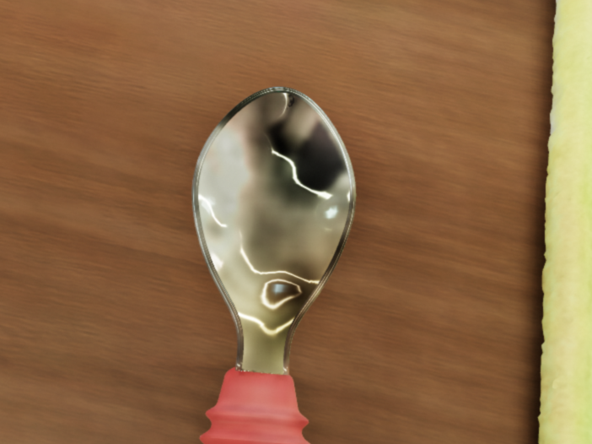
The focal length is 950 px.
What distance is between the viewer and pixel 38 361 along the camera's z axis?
0.206 metres

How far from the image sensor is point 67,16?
0.231 metres

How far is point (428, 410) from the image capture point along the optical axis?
0.682 ft

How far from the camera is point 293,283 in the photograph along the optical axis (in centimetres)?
17.1

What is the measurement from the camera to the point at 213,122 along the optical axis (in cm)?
22.5

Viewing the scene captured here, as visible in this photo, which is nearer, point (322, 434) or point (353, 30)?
point (322, 434)

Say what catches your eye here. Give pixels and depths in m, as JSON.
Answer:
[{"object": "spoon", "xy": [303, 178], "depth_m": 0.179}]

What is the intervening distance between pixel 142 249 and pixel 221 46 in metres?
0.054

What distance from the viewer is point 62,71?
22.6 centimetres

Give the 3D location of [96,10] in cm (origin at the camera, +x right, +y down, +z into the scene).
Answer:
(-4.9, -5.2, 23.2)

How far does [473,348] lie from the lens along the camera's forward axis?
21.3cm

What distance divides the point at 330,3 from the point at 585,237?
0.084 m

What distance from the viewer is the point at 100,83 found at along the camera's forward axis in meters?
0.226

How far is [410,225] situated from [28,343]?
0.089 meters

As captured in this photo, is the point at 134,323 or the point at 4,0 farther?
the point at 4,0

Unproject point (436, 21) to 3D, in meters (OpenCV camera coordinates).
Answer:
(0.035, -0.050, 0.237)
